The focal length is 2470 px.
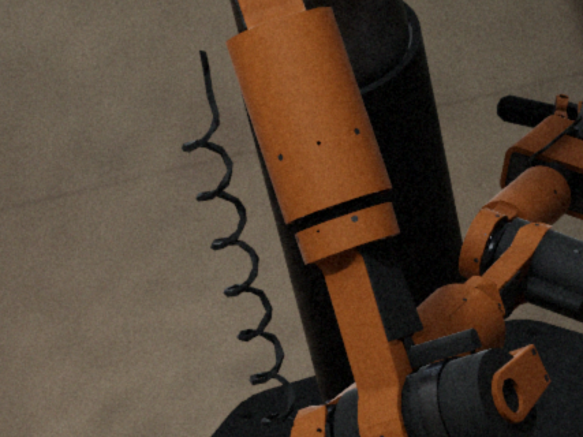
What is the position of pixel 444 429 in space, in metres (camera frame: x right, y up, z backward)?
(0.087, -0.120, -1.395)

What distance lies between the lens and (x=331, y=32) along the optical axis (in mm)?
1436

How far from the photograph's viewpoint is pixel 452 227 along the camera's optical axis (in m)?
2.13

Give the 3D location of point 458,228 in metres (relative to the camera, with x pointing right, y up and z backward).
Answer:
(0.146, -0.009, -2.153)

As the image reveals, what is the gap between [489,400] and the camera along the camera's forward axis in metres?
1.39

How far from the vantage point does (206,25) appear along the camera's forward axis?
3762mm

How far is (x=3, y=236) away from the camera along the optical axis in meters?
3.48

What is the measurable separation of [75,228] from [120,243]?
8.1 cm

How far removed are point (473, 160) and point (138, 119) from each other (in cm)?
52.4

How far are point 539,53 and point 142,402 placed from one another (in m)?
0.82

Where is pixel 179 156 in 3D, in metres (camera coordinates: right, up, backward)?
(-0.160, 0.089, -3.536)

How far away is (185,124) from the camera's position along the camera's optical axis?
3588mm

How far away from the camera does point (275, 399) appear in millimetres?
2570

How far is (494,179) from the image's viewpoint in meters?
3.37

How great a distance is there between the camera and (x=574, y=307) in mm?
1674
